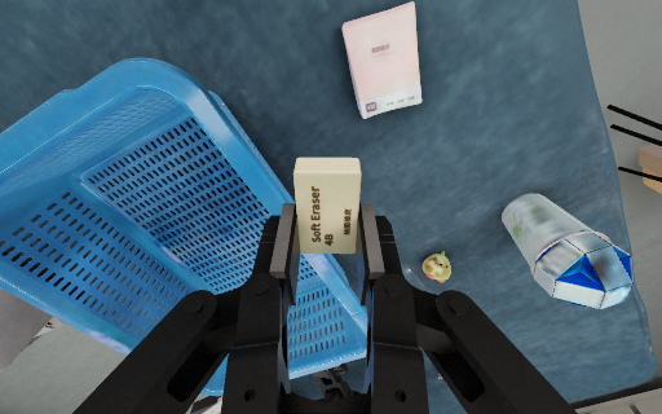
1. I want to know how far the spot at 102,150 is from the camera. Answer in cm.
Approx. 28.2 centimeters
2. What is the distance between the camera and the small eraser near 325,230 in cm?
Approx. 12.0 centimeters
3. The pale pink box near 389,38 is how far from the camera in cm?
Approx. 22.0 centimeters
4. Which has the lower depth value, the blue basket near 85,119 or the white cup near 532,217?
The blue basket
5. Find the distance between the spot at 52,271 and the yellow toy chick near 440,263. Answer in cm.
Approx. 41.3 centimeters
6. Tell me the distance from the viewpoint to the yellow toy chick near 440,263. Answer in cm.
Approx. 36.5 centimeters
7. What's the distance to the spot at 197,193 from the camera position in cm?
Approx. 32.0 centimeters
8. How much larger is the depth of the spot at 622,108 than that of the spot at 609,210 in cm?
Approx. 67.4 centimeters
